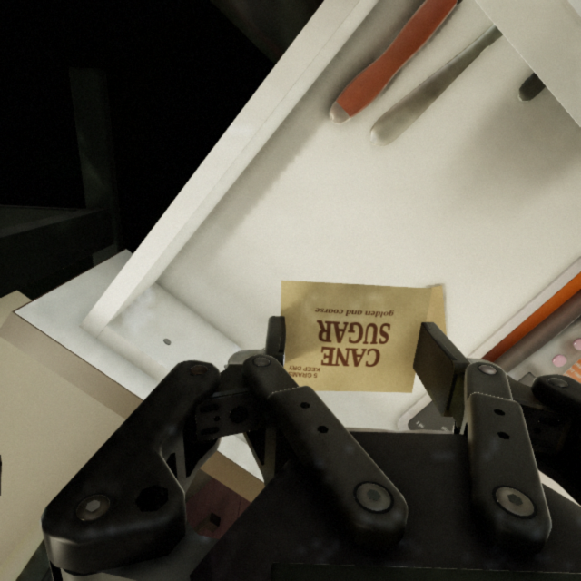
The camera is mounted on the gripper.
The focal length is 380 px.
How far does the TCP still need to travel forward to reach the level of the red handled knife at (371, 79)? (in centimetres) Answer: 13.6 cm.
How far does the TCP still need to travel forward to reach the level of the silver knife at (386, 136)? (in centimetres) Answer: 14.3 cm.
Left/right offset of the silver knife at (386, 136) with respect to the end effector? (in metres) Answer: It comes to 0.044 m to the right.
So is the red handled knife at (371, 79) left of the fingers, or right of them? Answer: Looks like right.
